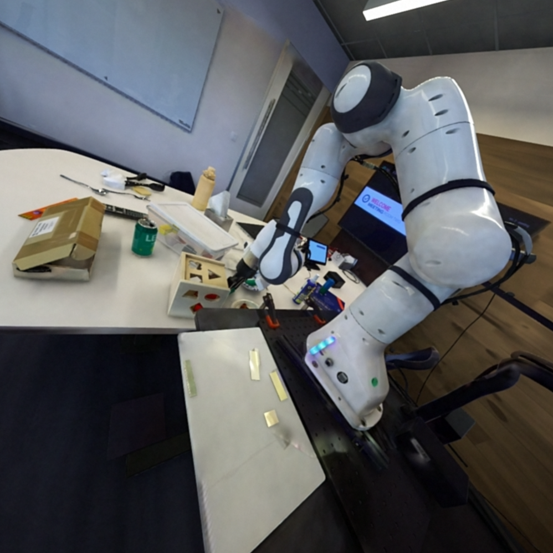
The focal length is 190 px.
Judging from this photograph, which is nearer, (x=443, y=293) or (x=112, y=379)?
(x=443, y=293)

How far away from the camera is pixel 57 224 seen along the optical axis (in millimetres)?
489

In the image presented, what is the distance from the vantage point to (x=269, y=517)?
0.241m

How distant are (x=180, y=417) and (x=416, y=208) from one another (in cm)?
131.0

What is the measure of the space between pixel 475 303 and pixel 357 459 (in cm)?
186.8

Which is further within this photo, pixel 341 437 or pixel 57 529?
pixel 57 529

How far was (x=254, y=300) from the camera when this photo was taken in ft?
2.676

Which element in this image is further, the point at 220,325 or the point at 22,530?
the point at 22,530

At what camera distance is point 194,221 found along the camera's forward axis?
2.630ft

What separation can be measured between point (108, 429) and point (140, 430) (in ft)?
0.417

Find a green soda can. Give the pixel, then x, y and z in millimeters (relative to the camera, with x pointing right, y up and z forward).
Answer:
(148, 226), at (-429, 163, 621)

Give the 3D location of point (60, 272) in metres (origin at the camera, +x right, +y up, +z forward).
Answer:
(-0.533, 0.008, 0.456)

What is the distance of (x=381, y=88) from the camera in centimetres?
32.2

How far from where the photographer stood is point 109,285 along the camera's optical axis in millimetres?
524

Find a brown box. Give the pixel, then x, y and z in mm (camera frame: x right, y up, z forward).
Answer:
(52, 237), at (-548, 94, 451)

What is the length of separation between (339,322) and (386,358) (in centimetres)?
91.3

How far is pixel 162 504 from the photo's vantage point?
0.749 meters

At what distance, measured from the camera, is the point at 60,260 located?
1.585 ft

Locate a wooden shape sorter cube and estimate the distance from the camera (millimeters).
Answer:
[182, 286], 498 millimeters

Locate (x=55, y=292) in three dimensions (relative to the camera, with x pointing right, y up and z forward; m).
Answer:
(-0.528, -0.040, 0.441)

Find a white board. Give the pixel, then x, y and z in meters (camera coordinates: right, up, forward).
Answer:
(251, 424), at (-0.043, -0.244, 0.309)
